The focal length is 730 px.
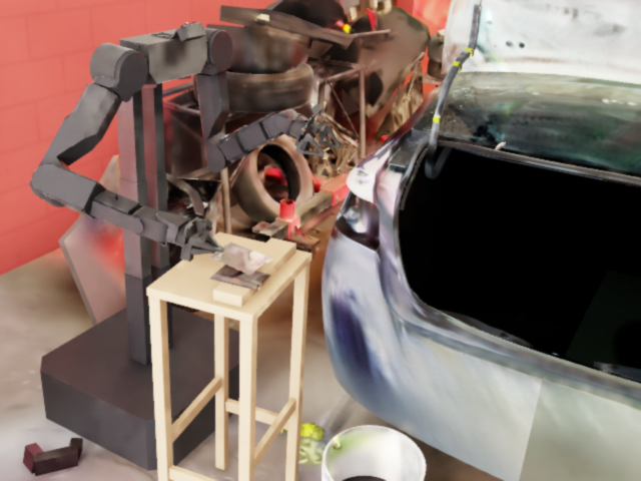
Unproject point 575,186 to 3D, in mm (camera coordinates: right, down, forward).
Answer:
(936, -197, 2699)

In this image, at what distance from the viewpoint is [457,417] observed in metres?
2.091

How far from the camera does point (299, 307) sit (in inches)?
83.86

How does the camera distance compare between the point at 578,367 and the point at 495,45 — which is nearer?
the point at 578,367

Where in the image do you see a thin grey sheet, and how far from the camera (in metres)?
(232,257), 1.871 metres

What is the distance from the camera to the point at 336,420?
9.146ft

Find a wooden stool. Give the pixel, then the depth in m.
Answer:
(223, 298), 1.802 m

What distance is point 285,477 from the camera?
241.9 cm

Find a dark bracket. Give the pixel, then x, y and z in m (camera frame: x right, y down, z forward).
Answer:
(50, 465), at (-0.898, 0.748, 2.443)

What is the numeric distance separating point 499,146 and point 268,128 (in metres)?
0.718

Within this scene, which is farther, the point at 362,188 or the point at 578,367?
the point at 362,188

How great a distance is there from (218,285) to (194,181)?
1.933m

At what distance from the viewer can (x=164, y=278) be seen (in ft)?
6.255

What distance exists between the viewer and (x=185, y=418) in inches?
85.14

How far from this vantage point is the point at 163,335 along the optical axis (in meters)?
1.919

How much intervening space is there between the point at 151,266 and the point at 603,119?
1.549 meters

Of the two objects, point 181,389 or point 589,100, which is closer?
point 589,100

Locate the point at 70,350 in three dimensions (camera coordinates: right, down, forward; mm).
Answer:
(-915, 402, 2690)

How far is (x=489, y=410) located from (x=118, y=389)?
1.247 meters

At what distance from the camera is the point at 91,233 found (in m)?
2.995
